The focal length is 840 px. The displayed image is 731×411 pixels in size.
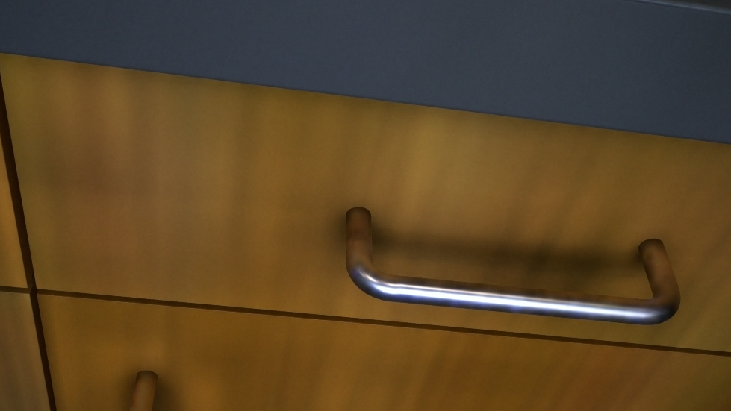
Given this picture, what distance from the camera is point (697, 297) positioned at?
11.78 inches

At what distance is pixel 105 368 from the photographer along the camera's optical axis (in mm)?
325

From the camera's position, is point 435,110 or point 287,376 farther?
point 287,376

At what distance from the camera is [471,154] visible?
24.8 centimetres

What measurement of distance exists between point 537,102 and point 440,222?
0.073 metres

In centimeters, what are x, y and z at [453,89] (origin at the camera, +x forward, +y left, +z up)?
(20.2, -2.1, 2.8)

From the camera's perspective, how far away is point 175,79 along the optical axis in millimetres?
227

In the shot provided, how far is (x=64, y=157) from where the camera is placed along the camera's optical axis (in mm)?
246

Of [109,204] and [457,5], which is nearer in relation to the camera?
[457,5]

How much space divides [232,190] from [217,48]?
73 mm

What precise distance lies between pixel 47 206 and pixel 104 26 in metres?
0.093

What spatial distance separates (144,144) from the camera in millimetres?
243

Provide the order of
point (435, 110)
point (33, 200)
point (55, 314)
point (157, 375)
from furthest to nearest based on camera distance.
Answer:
point (157, 375), point (55, 314), point (33, 200), point (435, 110)

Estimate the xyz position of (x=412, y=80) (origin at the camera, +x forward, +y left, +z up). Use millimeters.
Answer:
(200, -11, 30)

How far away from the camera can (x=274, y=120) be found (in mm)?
238

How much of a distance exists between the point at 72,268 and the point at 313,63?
134mm

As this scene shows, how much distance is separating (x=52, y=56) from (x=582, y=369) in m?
0.232

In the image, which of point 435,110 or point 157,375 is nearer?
point 435,110

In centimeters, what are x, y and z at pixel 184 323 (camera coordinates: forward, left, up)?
(30.6, 6.6, -4.3)

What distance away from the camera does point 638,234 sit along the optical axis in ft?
0.901

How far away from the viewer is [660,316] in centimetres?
25.5

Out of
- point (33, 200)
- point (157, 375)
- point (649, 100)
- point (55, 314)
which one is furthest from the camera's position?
point (157, 375)

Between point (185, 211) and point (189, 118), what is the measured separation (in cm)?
3.8
